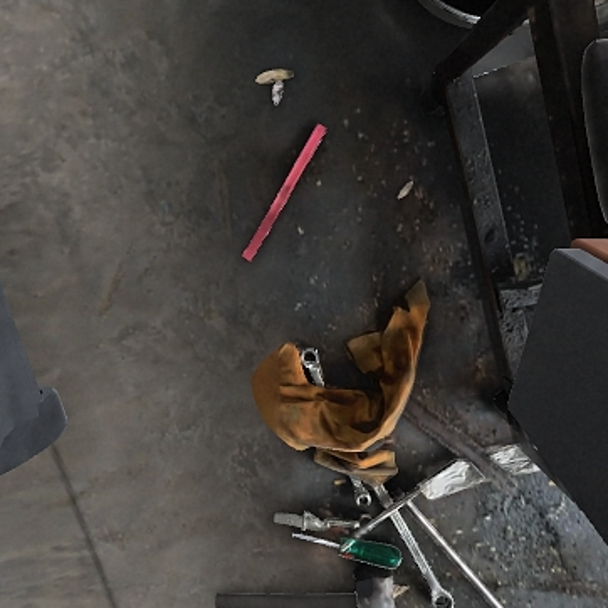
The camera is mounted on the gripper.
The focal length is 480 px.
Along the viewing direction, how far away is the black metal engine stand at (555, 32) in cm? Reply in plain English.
The black metal engine stand has a depth from the camera of 26.8 cm.
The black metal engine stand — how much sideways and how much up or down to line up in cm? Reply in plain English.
Aiming the tool tip at the black metal engine stand without moving forward requires 16.0 cm right and 5.2 cm up.
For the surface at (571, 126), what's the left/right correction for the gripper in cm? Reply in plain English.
The side offset from the fingertips to the surface at (571, 126) works out to 17.6 cm right.
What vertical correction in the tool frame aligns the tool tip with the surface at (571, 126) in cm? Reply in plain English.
From the hand camera's perspective, the surface at (571, 126) is offset from the gripper centerline by 0.5 cm up.
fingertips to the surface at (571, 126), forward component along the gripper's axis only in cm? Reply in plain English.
The along-axis distance from the fingertips to the surface at (571, 126) works out to 24.2 cm.
